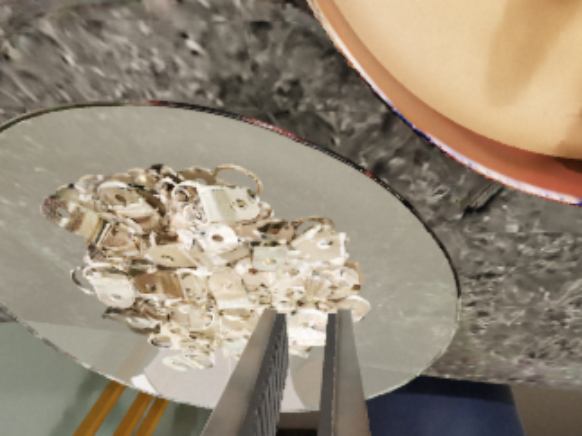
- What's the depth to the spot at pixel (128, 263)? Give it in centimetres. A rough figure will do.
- 16 centimetres.
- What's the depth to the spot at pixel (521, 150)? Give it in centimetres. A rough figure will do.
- 11 centimetres.
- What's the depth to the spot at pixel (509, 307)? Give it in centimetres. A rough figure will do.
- 17 centimetres.
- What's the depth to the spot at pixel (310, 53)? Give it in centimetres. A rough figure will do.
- 11 centimetres.
